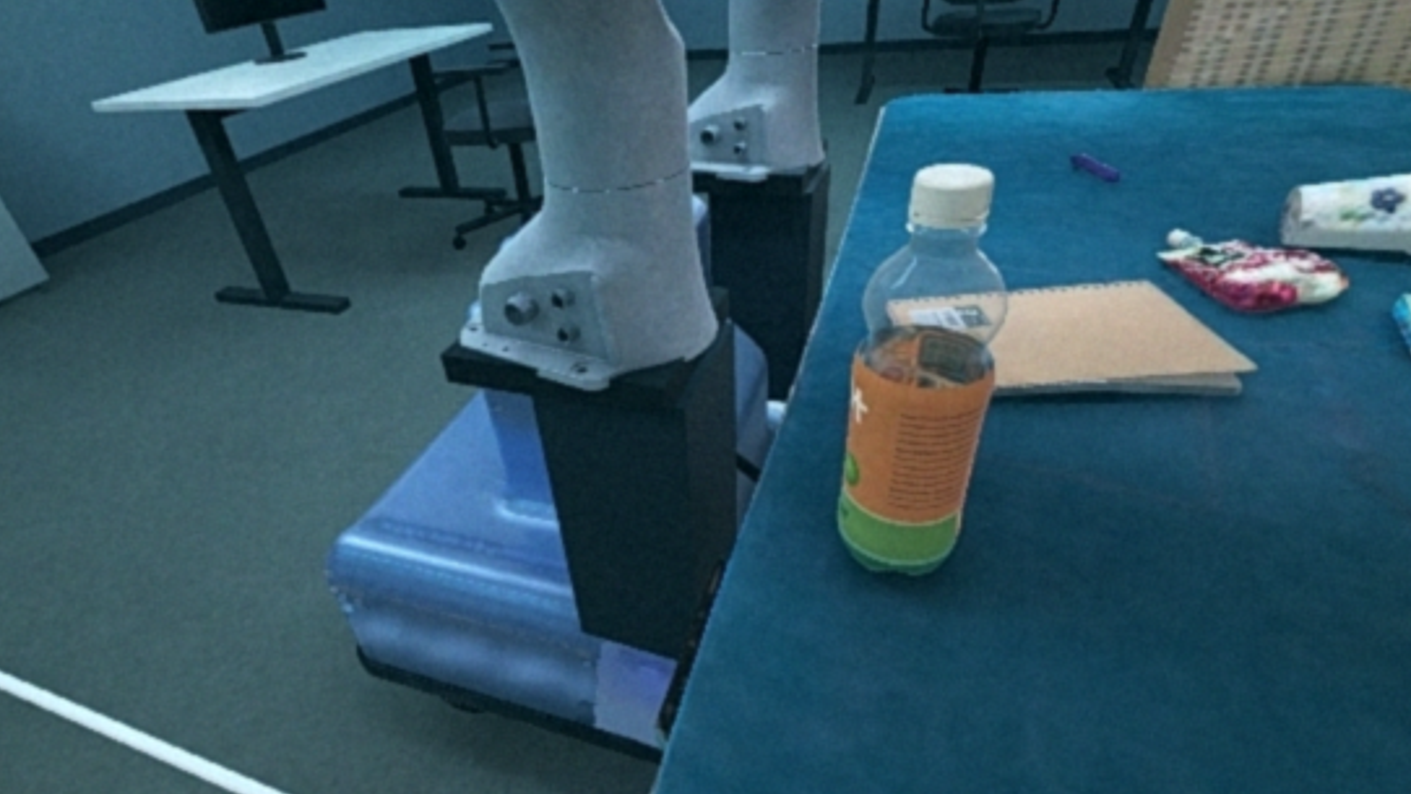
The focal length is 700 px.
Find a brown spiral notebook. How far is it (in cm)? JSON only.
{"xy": [1037, 352], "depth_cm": 52.6}
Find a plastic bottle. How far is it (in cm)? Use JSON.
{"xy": [909, 443], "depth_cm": 32.7}
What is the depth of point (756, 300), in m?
1.027
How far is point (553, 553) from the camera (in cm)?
91.8
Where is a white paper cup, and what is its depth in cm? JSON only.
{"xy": [1328, 219], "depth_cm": 62.0}
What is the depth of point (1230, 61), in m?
1.102
